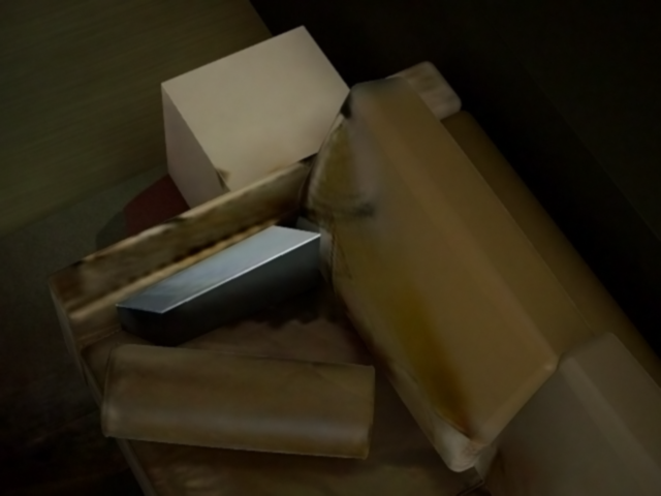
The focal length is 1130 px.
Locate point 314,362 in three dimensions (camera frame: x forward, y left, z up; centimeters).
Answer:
(206.7, 2.9, -20.9)

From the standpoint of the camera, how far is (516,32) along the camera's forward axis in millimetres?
2080

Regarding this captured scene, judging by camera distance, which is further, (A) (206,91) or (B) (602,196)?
(A) (206,91)

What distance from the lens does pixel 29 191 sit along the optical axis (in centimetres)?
286.5

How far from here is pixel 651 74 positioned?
2056 mm

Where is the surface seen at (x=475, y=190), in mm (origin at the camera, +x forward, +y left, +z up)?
(1982, -255, 101)

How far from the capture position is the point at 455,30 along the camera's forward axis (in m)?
2.21

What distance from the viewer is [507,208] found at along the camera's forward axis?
2152 millimetres

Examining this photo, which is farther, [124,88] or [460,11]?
[124,88]

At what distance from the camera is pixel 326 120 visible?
2573 mm

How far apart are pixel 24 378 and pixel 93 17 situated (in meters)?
1.09

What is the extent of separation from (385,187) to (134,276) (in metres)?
0.52

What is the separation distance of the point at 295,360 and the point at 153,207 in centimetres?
93.2

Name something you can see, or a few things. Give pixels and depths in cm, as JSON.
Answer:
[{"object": "bolster cushion", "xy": [154, 393], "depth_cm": 199.1}]

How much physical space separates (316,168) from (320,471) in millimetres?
575

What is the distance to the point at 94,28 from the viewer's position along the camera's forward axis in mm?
3136

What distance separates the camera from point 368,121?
6.645 feet

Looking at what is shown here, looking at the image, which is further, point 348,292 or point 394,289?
point 348,292
